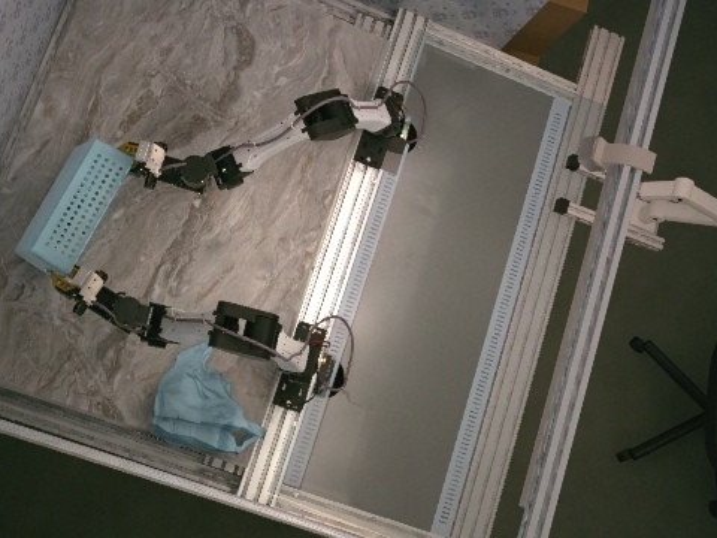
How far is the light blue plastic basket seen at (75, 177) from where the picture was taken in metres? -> 2.04 meters
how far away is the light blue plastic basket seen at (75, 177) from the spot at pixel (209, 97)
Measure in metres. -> 0.45 meters
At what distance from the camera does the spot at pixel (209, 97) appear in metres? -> 2.36 meters
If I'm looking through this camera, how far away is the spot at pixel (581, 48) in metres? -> 3.52 meters
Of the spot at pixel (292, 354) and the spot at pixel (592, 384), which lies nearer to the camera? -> the spot at pixel (292, 354)
